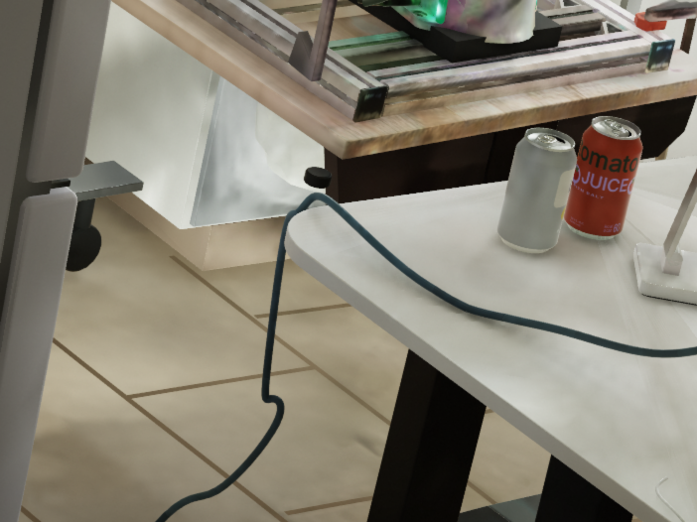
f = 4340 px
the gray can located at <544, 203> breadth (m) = 0.07
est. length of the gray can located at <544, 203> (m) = 0.13
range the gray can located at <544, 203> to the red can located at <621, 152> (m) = 0.11
